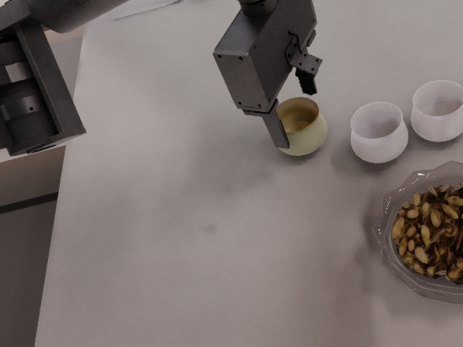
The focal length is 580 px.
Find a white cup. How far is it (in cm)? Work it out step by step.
Pixel: (439, 109)
Edges: (440, 80), (440, 141)
Size in the image = 141 - 80 = 61 px
Actual size: about 8.3 cm
Distance = focal length * actual size / size in the image = 580 * 8.3 / 61 = 78.9 cm
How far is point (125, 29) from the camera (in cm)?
110.9
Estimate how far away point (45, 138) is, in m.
0.66
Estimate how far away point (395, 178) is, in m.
0.77
